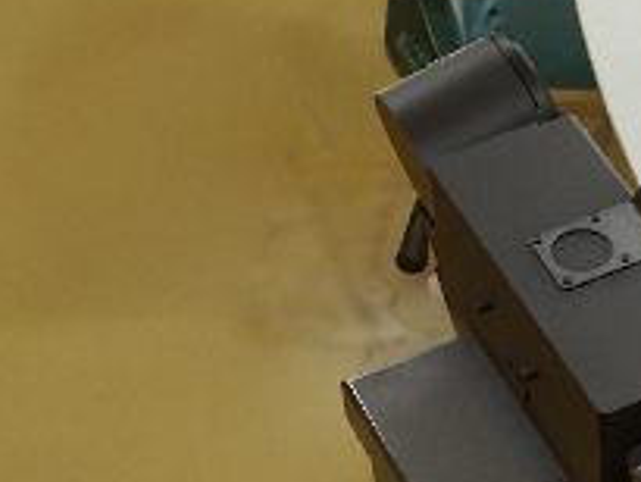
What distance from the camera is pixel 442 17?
2.96 meters

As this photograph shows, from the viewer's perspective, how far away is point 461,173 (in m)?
1.57

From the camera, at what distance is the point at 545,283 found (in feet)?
4.88

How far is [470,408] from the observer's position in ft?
5.16

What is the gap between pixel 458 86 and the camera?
64.42 inches

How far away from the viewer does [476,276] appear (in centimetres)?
156.1

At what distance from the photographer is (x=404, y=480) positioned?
1536 millimetres

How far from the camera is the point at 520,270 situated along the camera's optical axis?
1498 millimetres

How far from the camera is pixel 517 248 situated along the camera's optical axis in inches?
59.54

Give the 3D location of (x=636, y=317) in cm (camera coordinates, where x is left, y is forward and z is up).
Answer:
(-19.8, 145.7, -4.8)
